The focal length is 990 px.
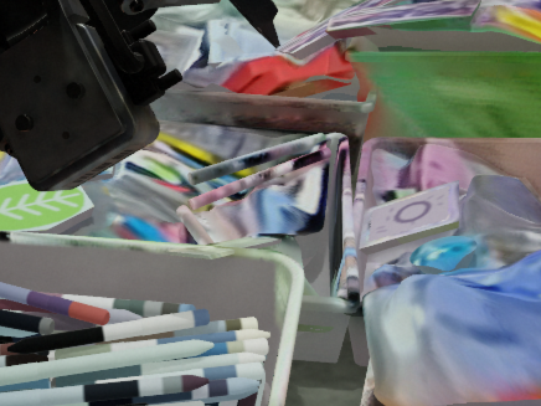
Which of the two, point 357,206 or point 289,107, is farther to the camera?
point 289,107

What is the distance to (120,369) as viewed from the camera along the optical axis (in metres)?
0.558

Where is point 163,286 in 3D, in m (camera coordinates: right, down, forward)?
(-0.067, 0.052, 0.617)

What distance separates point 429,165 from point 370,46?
15.4 centimetres

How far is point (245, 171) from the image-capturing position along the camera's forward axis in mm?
782

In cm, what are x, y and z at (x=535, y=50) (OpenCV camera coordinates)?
(21.7, -12.5, 82.4)

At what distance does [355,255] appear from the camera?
657 mm

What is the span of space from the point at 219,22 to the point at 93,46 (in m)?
0.642

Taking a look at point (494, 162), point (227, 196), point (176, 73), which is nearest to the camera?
point (176, 73)

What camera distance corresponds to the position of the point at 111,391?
0.530 metres

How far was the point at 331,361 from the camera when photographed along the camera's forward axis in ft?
2.134

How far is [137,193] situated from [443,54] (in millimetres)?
277

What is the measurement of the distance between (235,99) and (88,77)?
53.2 cm

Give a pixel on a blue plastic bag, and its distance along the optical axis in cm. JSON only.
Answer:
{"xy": [529, 337], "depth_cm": 54.4}

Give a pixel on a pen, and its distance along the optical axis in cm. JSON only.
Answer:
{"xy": [145, 324], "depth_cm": 57.8}

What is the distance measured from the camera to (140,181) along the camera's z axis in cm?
73.2

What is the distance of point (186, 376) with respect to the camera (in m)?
0.538

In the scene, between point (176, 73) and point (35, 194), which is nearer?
point (176, 73)

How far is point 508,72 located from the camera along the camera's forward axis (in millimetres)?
819
